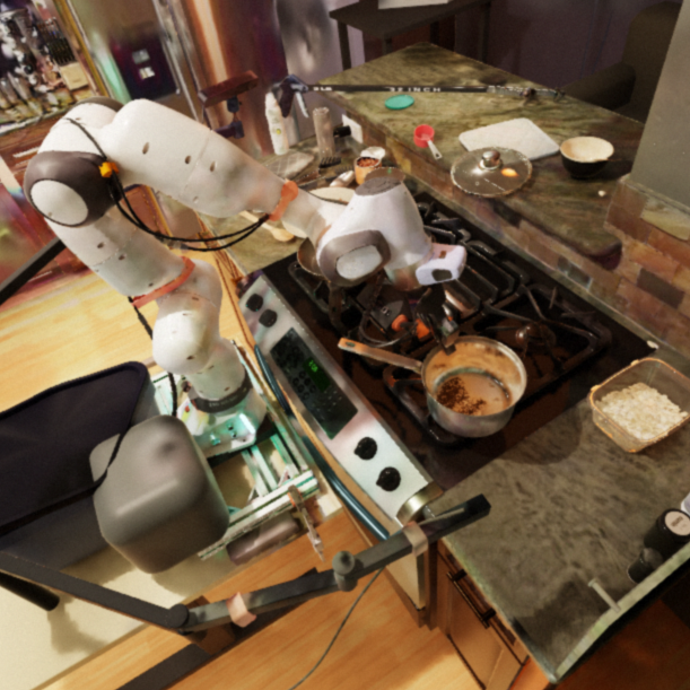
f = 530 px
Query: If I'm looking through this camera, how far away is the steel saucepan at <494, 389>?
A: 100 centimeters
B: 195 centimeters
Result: A
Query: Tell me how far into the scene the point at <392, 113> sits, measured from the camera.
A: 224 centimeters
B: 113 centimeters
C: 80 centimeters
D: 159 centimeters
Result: D
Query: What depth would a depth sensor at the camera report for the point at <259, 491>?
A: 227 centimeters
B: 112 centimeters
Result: B
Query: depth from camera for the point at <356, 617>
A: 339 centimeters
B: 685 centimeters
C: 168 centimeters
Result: C
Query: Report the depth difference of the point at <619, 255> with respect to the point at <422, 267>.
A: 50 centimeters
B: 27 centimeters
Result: B
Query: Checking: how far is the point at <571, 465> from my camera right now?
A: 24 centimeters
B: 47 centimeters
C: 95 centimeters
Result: C
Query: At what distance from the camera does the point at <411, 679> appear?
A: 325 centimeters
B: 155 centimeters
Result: B
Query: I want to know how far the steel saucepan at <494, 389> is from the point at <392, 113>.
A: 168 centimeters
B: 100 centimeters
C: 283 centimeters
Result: B
